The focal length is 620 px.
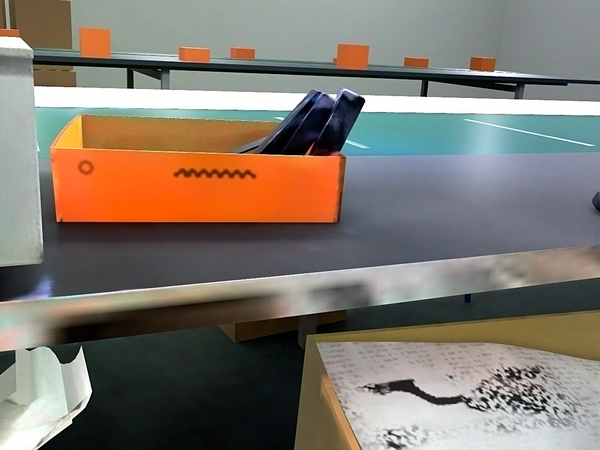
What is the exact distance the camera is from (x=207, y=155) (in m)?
0.446

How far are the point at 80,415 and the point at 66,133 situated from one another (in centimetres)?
115.8

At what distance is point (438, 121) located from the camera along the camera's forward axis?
1.240 metres

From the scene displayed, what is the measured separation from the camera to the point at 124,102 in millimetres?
1221

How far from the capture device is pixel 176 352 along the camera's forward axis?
180.5cm

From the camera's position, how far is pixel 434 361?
48.6 centimetres

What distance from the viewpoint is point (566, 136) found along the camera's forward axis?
1.132 metres

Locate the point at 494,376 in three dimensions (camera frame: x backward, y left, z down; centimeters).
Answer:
(-48.7, -15.3, 11.9)

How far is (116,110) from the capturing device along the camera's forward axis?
1102 millimetres

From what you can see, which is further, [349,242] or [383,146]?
[383,146]

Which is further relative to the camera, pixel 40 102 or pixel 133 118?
pixel 40 102

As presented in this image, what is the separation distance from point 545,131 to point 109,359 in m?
1.276

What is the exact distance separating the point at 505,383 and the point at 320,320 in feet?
5.136

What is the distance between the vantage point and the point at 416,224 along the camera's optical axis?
49.5cm

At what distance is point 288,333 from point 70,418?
1.635 metres

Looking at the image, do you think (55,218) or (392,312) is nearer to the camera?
(55,218)

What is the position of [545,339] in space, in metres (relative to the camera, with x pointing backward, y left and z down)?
(-0.544, -0.216, 0.101)

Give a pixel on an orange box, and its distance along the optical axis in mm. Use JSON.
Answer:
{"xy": [118, 147], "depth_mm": 608}
